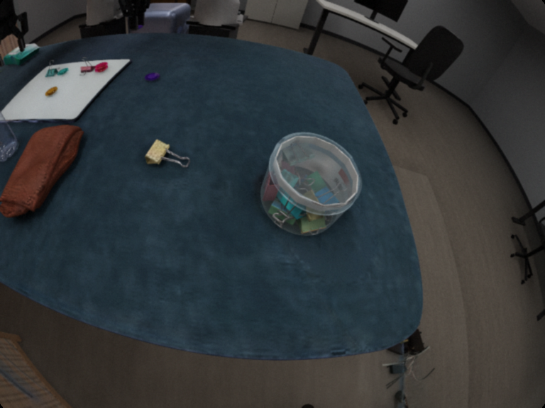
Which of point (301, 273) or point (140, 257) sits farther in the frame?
point (301, 273)

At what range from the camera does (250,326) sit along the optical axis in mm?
198

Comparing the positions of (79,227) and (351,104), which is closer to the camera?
(79,227)

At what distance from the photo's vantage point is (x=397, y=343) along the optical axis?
0.215m

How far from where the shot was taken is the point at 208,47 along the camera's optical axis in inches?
18.68

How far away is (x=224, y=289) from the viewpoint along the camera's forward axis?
0.696ft

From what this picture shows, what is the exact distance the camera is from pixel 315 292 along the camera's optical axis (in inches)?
9.09

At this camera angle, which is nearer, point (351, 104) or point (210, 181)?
point (210, 181)

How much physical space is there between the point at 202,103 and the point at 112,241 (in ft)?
0.837

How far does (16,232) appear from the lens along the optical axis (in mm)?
163

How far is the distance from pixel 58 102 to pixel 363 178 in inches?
22.36

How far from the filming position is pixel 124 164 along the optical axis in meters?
0.255

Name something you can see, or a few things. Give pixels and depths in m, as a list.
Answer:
- yellow binder clip (155,158): 0.258 m
- brown cloth (47,152): 0.204 m

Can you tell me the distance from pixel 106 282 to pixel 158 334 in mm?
74

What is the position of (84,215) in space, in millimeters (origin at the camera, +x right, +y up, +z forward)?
(-217, -13, 207)

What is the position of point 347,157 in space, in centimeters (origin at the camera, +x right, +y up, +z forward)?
(8.6, 5.3, 25.5)

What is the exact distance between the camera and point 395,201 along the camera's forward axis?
0.334 metres

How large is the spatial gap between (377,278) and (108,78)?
1.872 ft
